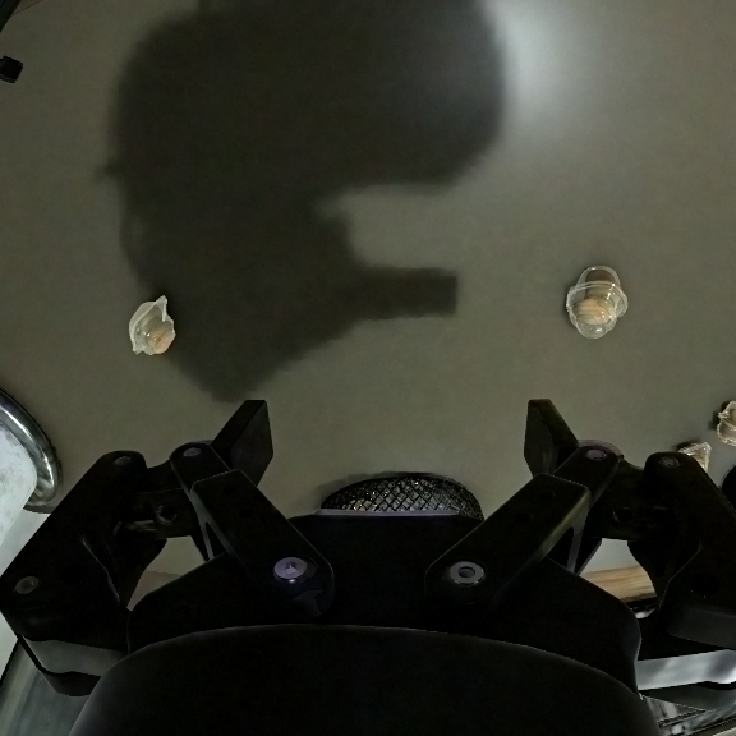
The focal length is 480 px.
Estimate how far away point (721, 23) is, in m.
0.215
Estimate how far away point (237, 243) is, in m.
0.308
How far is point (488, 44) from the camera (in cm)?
23.9
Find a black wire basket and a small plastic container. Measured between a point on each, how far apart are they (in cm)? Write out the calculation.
Black wire basket: pixel (349, 493), depth ≈ 43.9 cm
Small plastic container: pixel (735, 415), depth ≈ 36.5 cm
Difference in the image plane ≈ 36.1 cm
Depth difference = 43.9 − 36.5 = 7.4 cm
Distance = √(difference in the image plane² + depth difference²) = √(36.1² + 7.4²) = 36.9 cm
